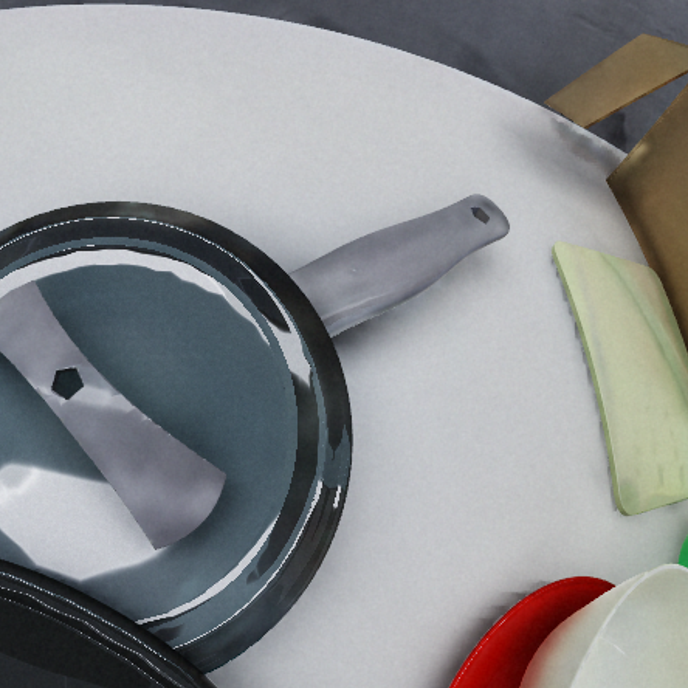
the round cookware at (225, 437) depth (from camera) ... 3.6 in
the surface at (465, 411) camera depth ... 5.8 in
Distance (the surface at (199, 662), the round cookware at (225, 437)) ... 1.8 in
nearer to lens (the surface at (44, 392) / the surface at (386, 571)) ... The surface at (44, 392)
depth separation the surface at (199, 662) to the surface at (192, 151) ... 3.9 in
